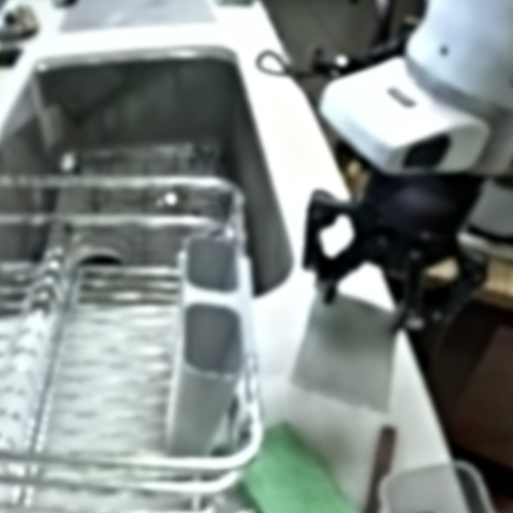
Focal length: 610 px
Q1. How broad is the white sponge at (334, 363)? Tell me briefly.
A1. 7.1 centimeters, roughly.

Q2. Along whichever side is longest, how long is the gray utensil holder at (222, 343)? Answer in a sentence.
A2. It's 18.2 centimeters long.

